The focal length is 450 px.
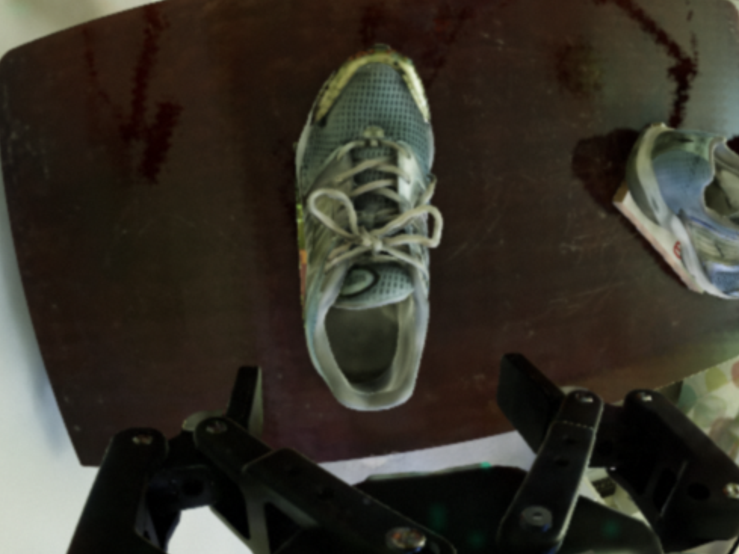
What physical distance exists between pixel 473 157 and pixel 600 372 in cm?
28.6

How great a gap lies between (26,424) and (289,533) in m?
0.51

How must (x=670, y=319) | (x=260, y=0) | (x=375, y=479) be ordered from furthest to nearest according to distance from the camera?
(x=670, y=319) → (x=260, y=0) → (x=375, y=479)

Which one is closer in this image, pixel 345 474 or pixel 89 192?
pixel 89 192

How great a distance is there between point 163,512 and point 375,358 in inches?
10.40

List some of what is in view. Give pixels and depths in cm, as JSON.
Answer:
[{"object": "grey shoe", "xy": [706, 198], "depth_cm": 37.9}]

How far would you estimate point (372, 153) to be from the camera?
290mm

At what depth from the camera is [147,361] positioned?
0.41 meters

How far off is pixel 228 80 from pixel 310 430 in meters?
0.35

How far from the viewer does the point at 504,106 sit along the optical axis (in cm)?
38.5

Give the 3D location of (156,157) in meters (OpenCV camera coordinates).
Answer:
(-0.190, -0.106, 0.361)

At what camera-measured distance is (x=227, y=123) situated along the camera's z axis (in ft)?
1.19

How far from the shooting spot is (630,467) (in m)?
0.11

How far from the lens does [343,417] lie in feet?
1.45

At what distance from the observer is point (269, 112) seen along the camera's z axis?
0.36 meters

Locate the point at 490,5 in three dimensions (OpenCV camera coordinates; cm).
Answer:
(12.1, -25.1, 36.0)

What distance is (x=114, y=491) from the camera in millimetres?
75

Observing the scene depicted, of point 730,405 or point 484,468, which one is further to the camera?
point 730,405
